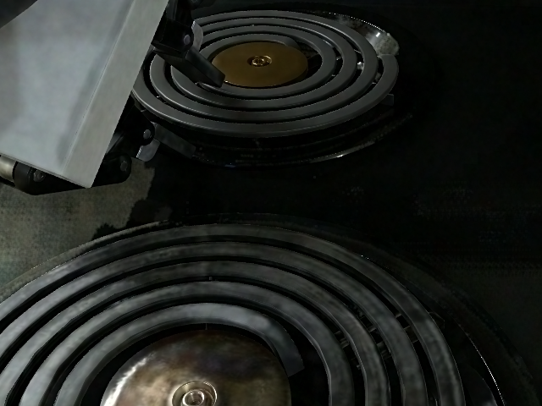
(1) I want to know how far the burner at (284, 105) is from the camera. No need to be exact.
Solution: 0.38 meters.
(2) distance from camera to the spot at pixel (436, 208)? No need to be exact.
Solution: 0.33 meters.
(3) Is the spot at pixel (467, 249) more distant from the camera than 0.42 meters? Return a boolean.
Solution: False
(4) In this picture, how far from the camera is the spot at pixel (344, 108)? No need to be exact.
Solution: 0.37 meters.
(5) From the camera's point of view, which is nearer: the spot at pixel (400, 334) or the spot at pixel (471, 150)?
Solution: The spot at pixel (400, 334).
(6) camera to the spot at pixel (188, 321) distance pls
No need to be exact.
Solution: 0.27 meters.
(7) depth from camera for the spot at pixel (528, 385)
No need to be exact.
Solution: 0.25 meters.
